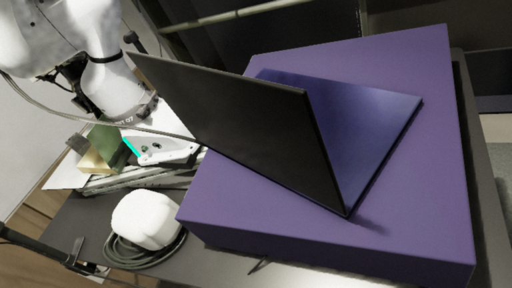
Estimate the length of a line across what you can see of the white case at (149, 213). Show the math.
True size ≈ 10.7 cm
Opposite edges: (135, 243), (160, 193)
Size in the image = √((160 − 135)² + (243 − 193)²) = 56 px
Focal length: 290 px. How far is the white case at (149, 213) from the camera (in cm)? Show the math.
Depth = focal length × true size / size in the image = 290 × 10.7 / 56 = 55.4 cm
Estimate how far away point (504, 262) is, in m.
0.404
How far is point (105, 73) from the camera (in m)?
0.599
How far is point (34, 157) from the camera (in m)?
1.132
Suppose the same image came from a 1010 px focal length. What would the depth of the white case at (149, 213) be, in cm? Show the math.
Depth = focal length × true size / size in the image = 1010 × 10.7 / 56 = 193.0 cm
